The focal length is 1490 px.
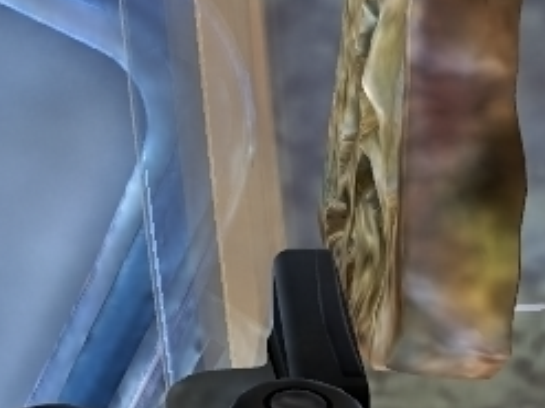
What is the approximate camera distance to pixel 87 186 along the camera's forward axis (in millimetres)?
251

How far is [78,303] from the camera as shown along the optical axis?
25.4 centimetres

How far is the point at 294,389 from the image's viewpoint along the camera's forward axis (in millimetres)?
128

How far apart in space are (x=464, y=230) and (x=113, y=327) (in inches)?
3.93

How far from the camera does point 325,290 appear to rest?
0.154m

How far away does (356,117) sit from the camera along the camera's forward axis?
0.229 meters

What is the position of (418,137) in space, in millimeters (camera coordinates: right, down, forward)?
(16, -7, 168)

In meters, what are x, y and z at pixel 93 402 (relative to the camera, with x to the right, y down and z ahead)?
(-0.031, 0.035, 0.260)

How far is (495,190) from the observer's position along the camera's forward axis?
170 millimetres

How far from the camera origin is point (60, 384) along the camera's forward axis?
25.9cm

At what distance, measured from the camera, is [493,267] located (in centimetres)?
17.2

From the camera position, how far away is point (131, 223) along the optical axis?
0.250 meters

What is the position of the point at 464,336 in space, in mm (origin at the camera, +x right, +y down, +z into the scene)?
(22, 15, 172)
